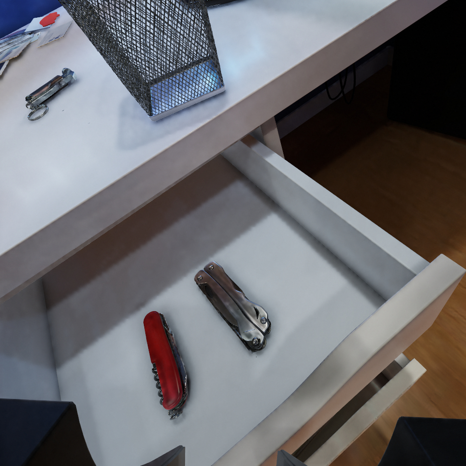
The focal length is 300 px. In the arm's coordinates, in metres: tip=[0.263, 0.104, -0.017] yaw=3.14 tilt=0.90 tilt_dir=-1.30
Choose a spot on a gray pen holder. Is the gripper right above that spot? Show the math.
Gray pen holder: at (174, 91)
Where the gripper would land: (255, 455)
Error right in the picture ~ -0.063 m
Error up in the picture ~ 0.268 m
Picture right, in the arm's axes = (cos(yaw), sin(yaw)) = (cos(3.14), sin(3.14)) = (-1.000, 0.002)
Picture up, in the arm's axes = (-sin(yaw), cos(yaw)) = (-0.002, -1.000)
Move = error right * picture right + error up * picture up = -0.063 * (-1.000, 0.002) + 0.268 * (-0.002, -1.000) = (0.062, -0.268) m
Goal = tip + move = (0.263, 0.104) + (0.062, -0.268) = (0.325, -0.164) m
Length of the move = sqrt(0.062**2 + (-0.268)**2) = 0.275 m
Lined up (within 0.02 m)? 0.275 >= 0.02, so no
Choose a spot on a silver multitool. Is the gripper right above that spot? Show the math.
Silver multitool: at (257, 325)
Where the gripper would land: (255, 455)
Error right in the picture ~ -0.012 m
Error up in the picture ~ 0.086 m
Picture right, in the arm's axes = (cos(yaw), sin(yaw)) = (cos(3.14), sin(3.14)) = (-1.000, 0.002)
Picture up, in the arm's axes = (-sin(yaw), cos(yaw)) = (-0.002, -1.000)
Move = error right * picture right + error up * picture up = -0.012 * (-1.000, 0.002) + 0.086 * (-0.002, -1.000) = (0.012, -0.086) m
Goal = tip + move = (0.263, 0.104) + (0.012, -0.086) = (0.275, 0.018) m
Length of the move = sqrt(0.012**2 + (-0.086)**2) = 0.087 m
Lined up (within 0.02 m)? 0.087 >= 0.02, so no
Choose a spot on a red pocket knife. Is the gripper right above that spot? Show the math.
Red pocket knife: at (160, 333)
Where the gripper would land: (255, 455)
Error right in the picture ~ -0.106 m
Error up in the picture ~ 0.084 m
Picture right, in the arm's axes = (cos(yaw), sin(yaw)) = (cos(3.14), sin(3.14)) = (-1.000, 0.002)
Picture up, in the arm's axes = (-sin(yaw), cos(yaw)) = (-0.002, -1.000)
Move = error right * picture right + error up * picture up = -0.106 * (-1.000, 0.002) + 0.084 * (-0.002, -1.000) = (0.106, -0.084) m
Goal = tip + move = (0.263, 0.104) + (0.106, -0.084) = (0.369, 0.020) m
Length of the move = sqrt(0.106**2 + (-0.084)**2) = 0.135 m
Lined up (within 0.02 m)? 0.135 >= 0.02, so no
